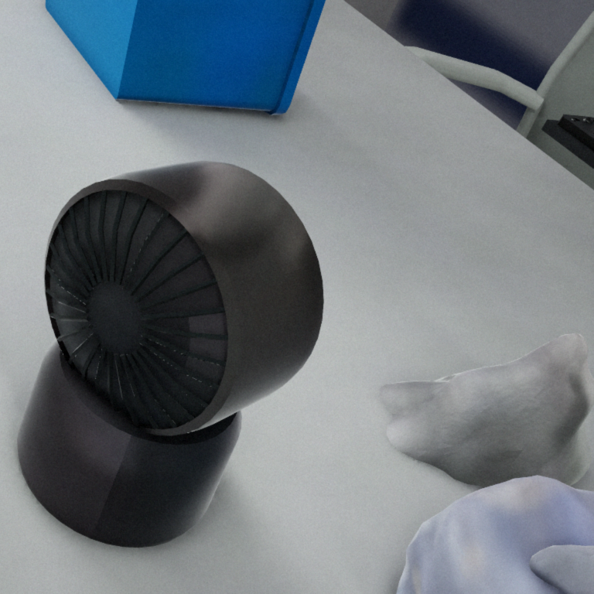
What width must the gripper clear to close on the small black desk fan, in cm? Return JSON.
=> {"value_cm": 8.4}
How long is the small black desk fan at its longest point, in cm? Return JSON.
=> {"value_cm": 14.3}
